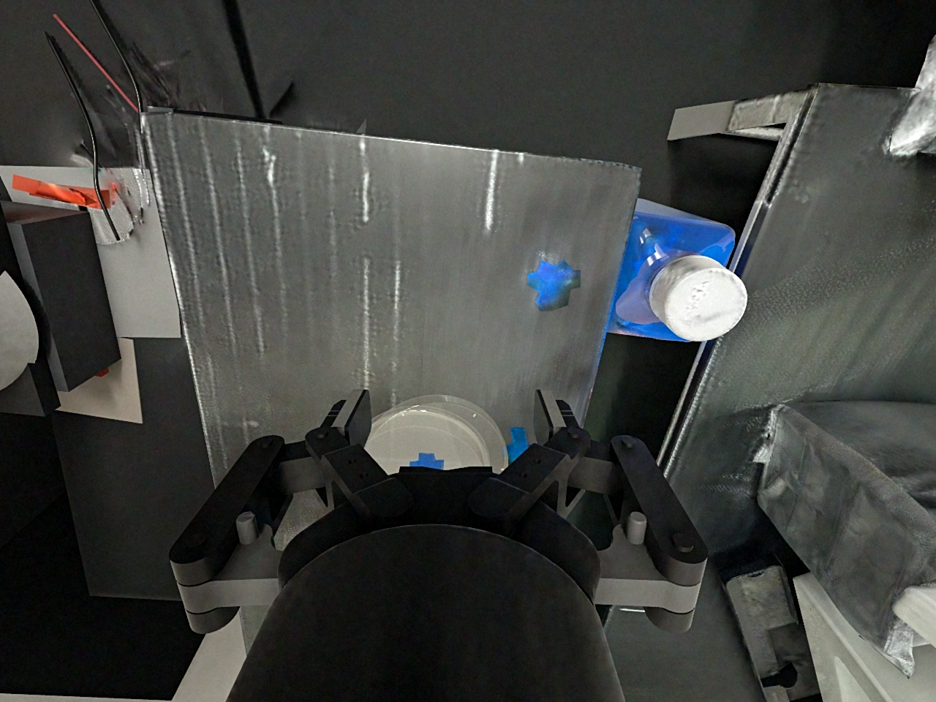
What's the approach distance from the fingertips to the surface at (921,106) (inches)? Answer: Roughly 2.1 in
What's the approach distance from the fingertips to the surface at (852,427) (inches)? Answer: Roughly 1.3 in
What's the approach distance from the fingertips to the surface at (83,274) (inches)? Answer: Roughly 7.2 in
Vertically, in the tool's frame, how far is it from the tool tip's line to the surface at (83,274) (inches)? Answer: 1.1 in up
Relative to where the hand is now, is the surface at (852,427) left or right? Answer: Right
